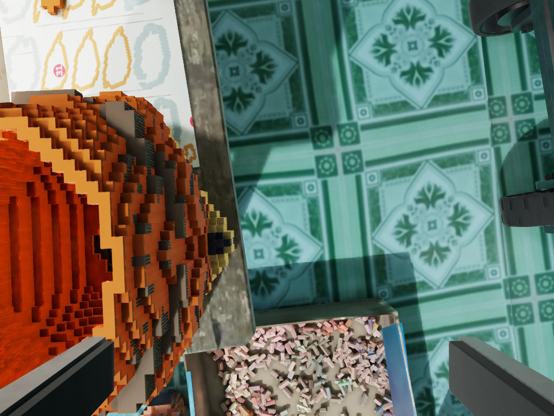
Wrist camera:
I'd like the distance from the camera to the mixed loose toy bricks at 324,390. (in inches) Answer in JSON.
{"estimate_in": 26.6}
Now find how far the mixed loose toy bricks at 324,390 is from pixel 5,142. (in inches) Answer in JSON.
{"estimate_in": 23.6}
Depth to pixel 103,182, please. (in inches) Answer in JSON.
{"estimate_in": 8.8}
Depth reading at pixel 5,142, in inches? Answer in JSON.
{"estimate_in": 10.1}
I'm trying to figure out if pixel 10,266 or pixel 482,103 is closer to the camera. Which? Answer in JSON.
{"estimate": "pixel 10,266"}
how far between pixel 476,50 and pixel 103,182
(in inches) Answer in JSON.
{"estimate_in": 27.8}
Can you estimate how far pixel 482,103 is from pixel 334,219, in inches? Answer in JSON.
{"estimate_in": 12.9}
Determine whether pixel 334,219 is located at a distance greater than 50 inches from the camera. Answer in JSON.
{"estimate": false}
